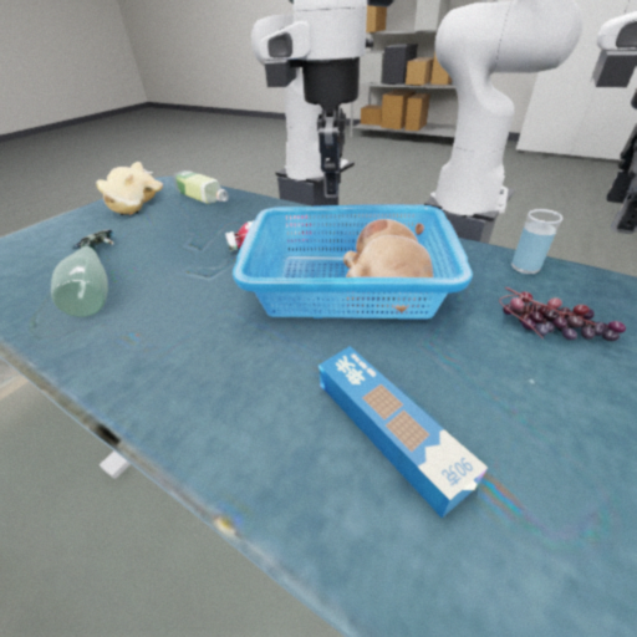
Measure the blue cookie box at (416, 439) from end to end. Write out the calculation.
Actual size ≈ 21.4 cm
Edge pixels: (337, 353), (467, 496)
Size in the image = √((467 - 337)² + (496 - 353)²) = 193 px
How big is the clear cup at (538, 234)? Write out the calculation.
Actual size ≈ 11.5 cm
Edge pixels: (524, 273), (547, 210)
Size in the image = √((547 - 524)² + (273 - 210)²) = 67 px
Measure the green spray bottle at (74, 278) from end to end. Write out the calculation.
Actual size ≈ 11.7 cm
Edge pixels: (64, 257), (93, 314)
Size in the image = √((93 - 64)² + (314 - 257)²) = 64 px
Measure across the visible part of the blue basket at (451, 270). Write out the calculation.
Actual size ≈ 34.6 cm
Edge pixels: (236, 261), (467, 261)
Size in the image = 467 - 236 = 231 px
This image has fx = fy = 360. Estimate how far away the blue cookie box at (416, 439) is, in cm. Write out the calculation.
Distance = focal length · actual size / size in the image = 360 · 21.4 / 193 = 39.9 cm
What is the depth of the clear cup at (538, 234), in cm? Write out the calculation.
Distance = focal length · actual size / size in the image = 360 · 11.5 / 67 = 61.8 cm
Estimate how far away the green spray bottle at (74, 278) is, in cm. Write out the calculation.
Distance = focal length · actual size / size in the image = 360 · 11.7 / 64 = 65.8 cm
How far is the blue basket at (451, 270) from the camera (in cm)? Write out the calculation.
Distance = focal length · actual size / size in the image = 360 · 34.6 / 231 = 53.9 cm
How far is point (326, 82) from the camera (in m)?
0.45
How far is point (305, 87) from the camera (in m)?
0.47
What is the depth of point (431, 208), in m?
0.68
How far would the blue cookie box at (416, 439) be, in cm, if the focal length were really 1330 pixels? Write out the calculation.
Distance = focal length · actual size / size in the image = 1330 · 21.4 / 193 = 147.5 cm
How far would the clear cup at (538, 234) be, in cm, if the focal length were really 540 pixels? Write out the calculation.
Distance = focal length · actual size / size in the image = 540 · 11.5 / 67 = 92.7 cm
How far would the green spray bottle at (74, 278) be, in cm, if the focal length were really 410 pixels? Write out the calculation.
Distance = focal length · actual size / size in the image = 410 · 11.7 / 64 = 75.0 cm
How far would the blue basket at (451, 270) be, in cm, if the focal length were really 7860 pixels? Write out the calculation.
Distance = focal length · actual size / size in the image = 7860 · 34.6 / 231 = 1177.3 cm
